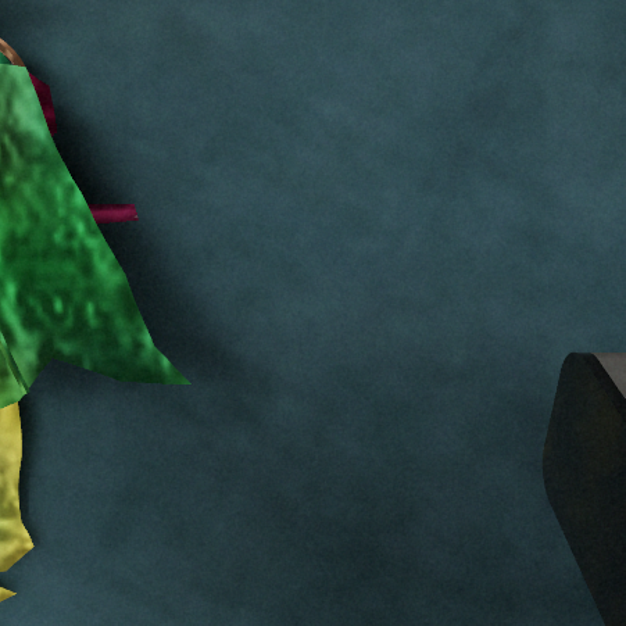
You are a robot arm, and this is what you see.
The sideways correction needed to align the end effector with the surface at x=447, y=38 is 1.5 inches right.
Looking down the gripper's axis, the fingertips are behind the surface at x=447, y=38 by 3.6 inches.
In the plane normal to the approach direction, the tool must move to align with the surface at x=446, y=523 by 1.6 inches right and 3.0 inches down.
Ignoring sideways offset, the surface at x=446, y=523 is ahead of the fingertips along the approach axis by 2.0 inches.
